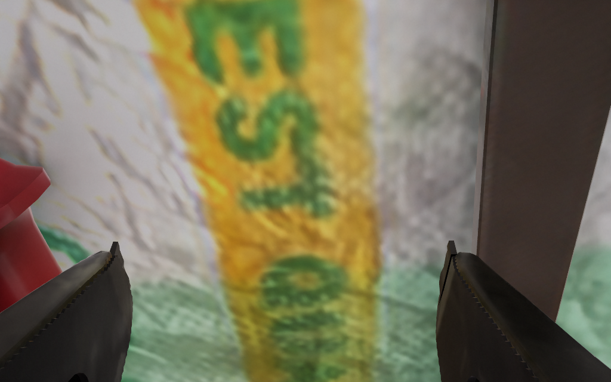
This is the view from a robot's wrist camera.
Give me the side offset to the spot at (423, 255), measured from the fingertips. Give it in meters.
right: 0.036 metres
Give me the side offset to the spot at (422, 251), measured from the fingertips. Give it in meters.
right: 0.035 metres
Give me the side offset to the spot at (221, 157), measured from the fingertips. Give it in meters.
left: 0.015 metres
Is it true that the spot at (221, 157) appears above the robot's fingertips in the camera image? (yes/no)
yes
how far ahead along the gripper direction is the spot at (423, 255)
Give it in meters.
0.040 metres
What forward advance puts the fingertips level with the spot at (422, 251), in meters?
0.040 metres
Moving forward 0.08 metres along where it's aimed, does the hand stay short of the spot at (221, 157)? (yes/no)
no
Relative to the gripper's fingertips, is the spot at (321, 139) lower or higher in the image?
higher
